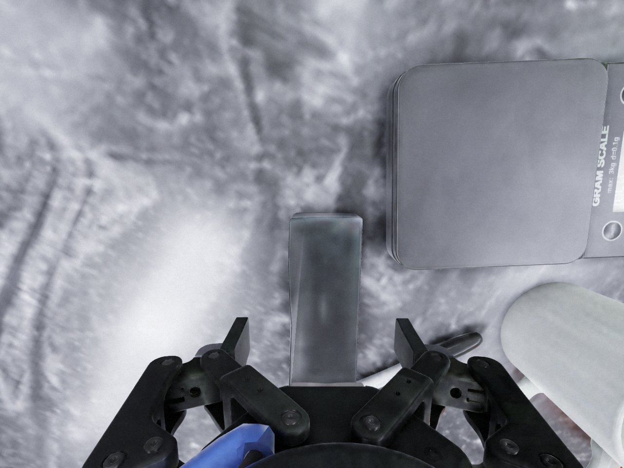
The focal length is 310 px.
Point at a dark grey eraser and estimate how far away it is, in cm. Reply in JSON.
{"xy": [314, 274], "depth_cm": 20.4}
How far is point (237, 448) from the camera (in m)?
0.079
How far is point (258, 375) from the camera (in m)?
0.119
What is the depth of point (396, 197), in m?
0.198
